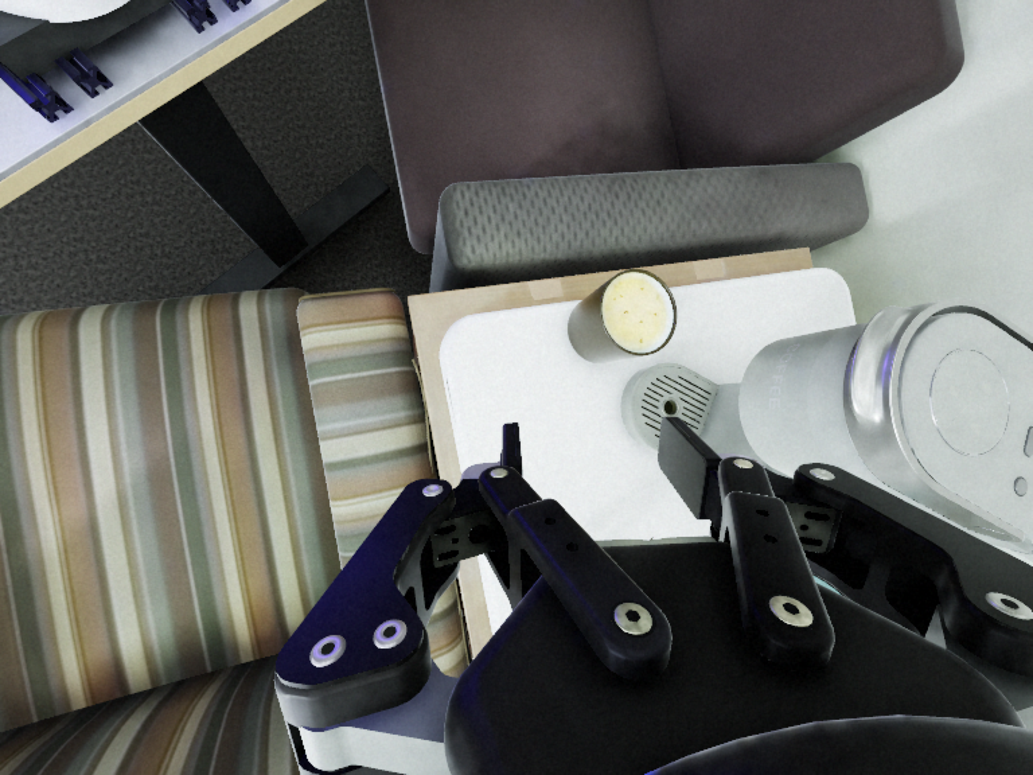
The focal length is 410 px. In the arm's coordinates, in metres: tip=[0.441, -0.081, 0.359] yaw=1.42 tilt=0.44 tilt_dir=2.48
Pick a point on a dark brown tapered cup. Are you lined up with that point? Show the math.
Dark brown tapered cup: pixel (605, 322)
Where the gripper would land: (477, 422)
Error right in the image ≈ 0.118 m
Error up in the image ≈ 0.097 m
Image right, in the arm's axes = (cos(yaw), sin(yaw)) = (cos(1.42), sin(1.42)) = (0.150, 0.989)
Image up, in the arm's axes = (-sin(yaw), cos(yaw)) = (-0.989, 0.150)
Move = error right · image right + error up · image up = 0.118 · (0.150, 0.989) + 0.097 · (-0.989, 0.150) = (-0.078, 0.131) m
Target = tip + move = (0.441, -0.081) + (-0.078, 0.131) = (0.363, 0.050) m
Distance to move = √((-0.078)² + 0.131²) = 0.152 m
Lined up (within 0.02 m)? 0.152 ≥ 0.02, so no
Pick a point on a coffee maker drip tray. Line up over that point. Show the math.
Coffee maker drip tray: pixel (624, 409)
Where the gripper would land: (477, 422)
Error right in the image ≈ 0.176 m
Error up in the image ≈ 0.008 m
Image right, in the arm's axes = (cos(yaw), sin(yaw)) = (cos(1.42), sin(1.42)) = (0.150, 0.989)
Image up, in the arm's axes = (-sin(yaw), cos(yaw)) = (-0.989, 0.150)
Move = error right · image right + error up · image up = 0.176 · (0.150, 0.989) + 0.008 · (-0.989, 0.150) = (0.018, 0.175) m
Target = tip + move = (0.441, -0.081) + (0.018, 0.175) = (0.459, 0.094) m
Distance to move = √(0.018² + 0.175²) = 0.176 m
Lined up to begin with (within 0.02 m)? 0.176 ≥ 0.02, so no
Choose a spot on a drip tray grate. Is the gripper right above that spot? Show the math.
Drip tray grate: pixel (671, 408)
Where the gripper would land: (477, 422)
Error right in the image ≈ 0.239 m
Error up in the image ≈ 0.008 m
Image right, in the arm's axes = (cos(yaw), sin(yaw)) = (cos(1.42), sin(1.42)) = (0.150, 0.989)
Image up, in the arm's axes = (-sin(yaw), cos(yaw)) = (-0.989, 0.150)
Move = error right · image right + error up · image up = 0.239 · (0.150, 0.989) + 0.008 · (-0.989, 0.150) = (0.028, 0.238) m
Target = tip + move = (0.441, -0.081) + (0.028, 0.238) = (0.469, 0.157) m
Distance to move = √(0.028² + 0.238²) = 0.240 m
Lined up (within 0.02 m)? 0.240 ≥ 0.02, so no
